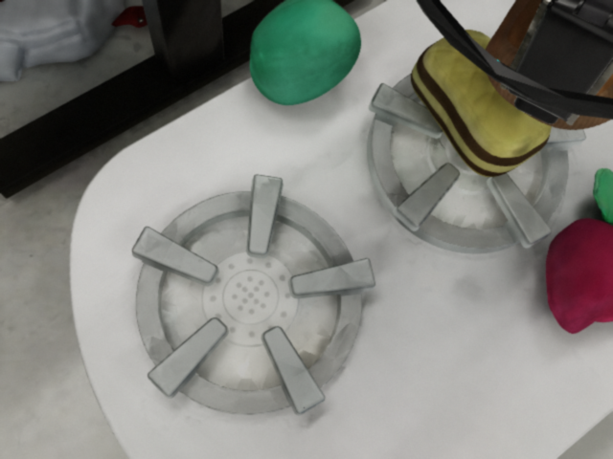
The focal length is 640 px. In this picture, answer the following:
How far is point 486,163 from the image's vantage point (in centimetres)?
37.3

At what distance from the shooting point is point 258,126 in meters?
0.42

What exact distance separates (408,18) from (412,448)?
286 millimetres

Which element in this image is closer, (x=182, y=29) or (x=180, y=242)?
(x=180, y=242)

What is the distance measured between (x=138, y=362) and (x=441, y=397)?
0.18 meters

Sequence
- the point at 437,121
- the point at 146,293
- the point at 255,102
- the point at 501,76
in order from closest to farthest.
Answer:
1. the point at 501,76
2. the point at 146,293
3. the point at 437,121
4. the point at 255,102

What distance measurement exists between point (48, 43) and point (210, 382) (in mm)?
678

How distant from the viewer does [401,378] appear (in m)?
0.38

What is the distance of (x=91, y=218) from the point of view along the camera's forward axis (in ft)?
1.27

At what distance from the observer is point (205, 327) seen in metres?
0.35

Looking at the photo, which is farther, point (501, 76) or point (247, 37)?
point (247, 37)

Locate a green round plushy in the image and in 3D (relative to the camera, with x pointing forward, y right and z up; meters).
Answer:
(307, 61), at (0.376, 0.001, 0.098)

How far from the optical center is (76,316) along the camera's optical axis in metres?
0.37

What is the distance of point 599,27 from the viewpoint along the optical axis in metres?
0.21

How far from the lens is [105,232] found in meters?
0.39

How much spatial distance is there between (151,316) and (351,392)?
12.2 cm

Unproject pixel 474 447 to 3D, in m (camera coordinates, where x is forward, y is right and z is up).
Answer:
(0.372, 0.097, -0.126)

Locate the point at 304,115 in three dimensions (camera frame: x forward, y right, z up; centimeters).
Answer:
(42.2, -0.2, 7.5)
